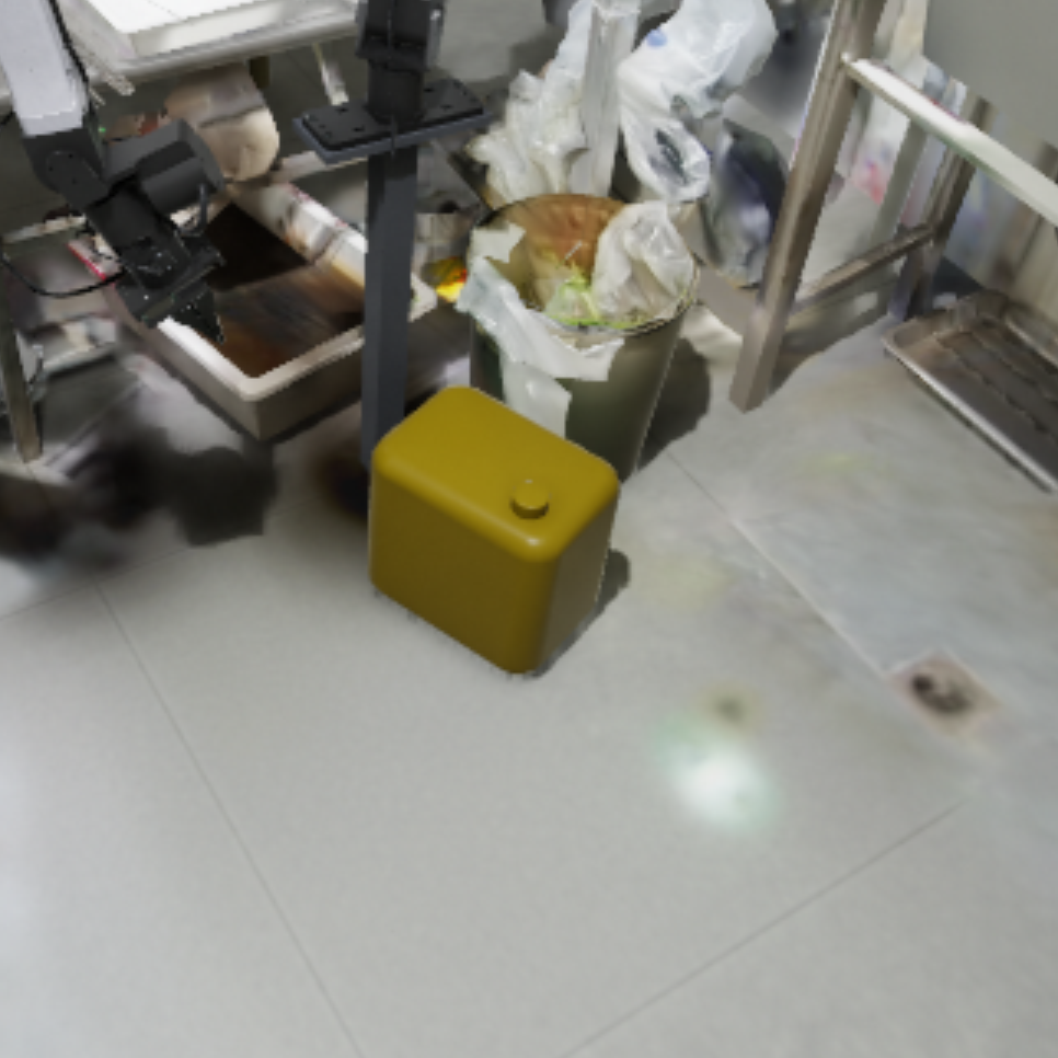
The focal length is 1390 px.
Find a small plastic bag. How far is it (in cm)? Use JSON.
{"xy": [688, 182], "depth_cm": 188.5}
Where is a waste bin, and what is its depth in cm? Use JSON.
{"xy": [593, 399], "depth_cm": 178.0}
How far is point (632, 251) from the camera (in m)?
1.860
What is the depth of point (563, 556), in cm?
156.9
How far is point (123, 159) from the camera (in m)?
1.245
